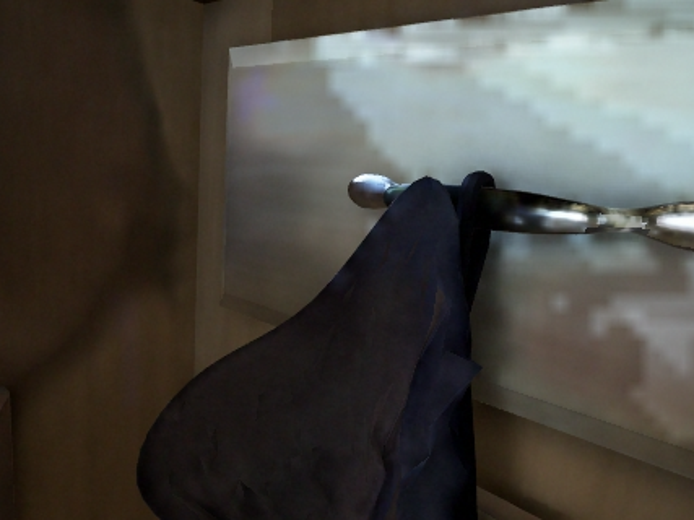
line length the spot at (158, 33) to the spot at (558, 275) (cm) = 22.7
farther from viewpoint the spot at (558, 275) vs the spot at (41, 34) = spot at (41, 34)
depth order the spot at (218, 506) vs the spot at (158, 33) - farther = spot at (158, 33)
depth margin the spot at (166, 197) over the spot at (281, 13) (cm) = 3.7
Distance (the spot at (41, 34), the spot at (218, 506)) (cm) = 20.8
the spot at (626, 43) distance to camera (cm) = 14.5
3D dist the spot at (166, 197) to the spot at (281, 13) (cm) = 11.4
